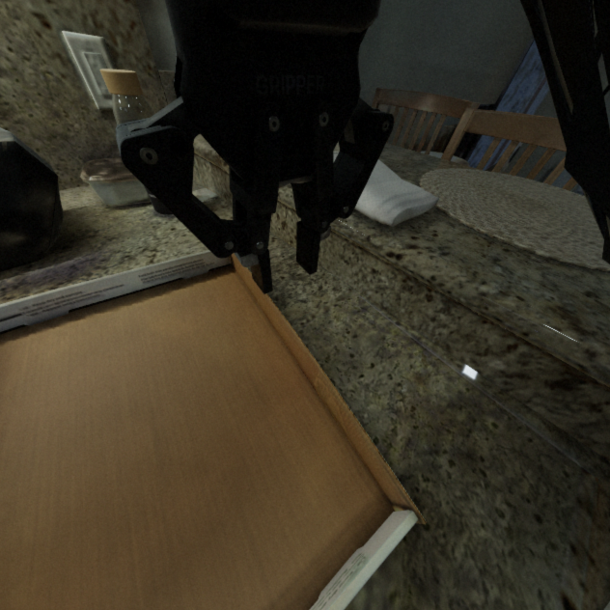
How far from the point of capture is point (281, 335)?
0.303m

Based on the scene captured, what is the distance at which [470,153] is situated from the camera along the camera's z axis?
124.1 centimetres

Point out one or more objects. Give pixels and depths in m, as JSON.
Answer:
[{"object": "chair", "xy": [546, 130], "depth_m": 0.593}, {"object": "lidded dish", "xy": [109, 195], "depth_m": 0.489}]

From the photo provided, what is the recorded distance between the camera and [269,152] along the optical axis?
0.093 metres

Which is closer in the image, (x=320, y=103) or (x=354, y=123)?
(x=320, y=103)

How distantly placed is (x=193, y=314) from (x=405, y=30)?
64.09 inches

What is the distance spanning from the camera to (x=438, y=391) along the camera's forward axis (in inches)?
10.84

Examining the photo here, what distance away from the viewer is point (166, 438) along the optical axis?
21.7 cm

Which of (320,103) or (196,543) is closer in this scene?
(320,103)

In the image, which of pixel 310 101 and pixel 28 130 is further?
pixel 28 130

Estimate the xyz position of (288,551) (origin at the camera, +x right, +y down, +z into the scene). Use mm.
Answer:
(-14, 197, 175)

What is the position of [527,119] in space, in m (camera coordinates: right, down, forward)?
(0.620, -0.520, 0.605)

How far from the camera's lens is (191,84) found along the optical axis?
0.073 m

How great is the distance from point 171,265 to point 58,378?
187 mm

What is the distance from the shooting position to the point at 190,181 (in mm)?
88

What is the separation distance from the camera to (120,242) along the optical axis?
1.392 feet

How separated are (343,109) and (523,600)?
14.29 inches

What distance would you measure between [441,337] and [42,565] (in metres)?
0.441
